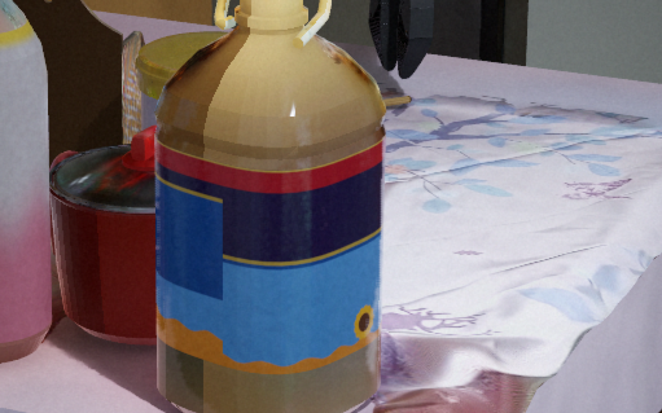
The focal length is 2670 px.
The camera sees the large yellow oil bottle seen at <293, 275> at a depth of 1.91 m.
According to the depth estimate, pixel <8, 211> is 2.04 m from the camera.
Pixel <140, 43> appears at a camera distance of 2.47 m.
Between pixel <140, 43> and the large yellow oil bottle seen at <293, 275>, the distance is 0.61 m.
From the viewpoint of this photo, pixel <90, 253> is 2.09 m away.
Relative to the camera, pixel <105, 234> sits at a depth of 2.08 m.
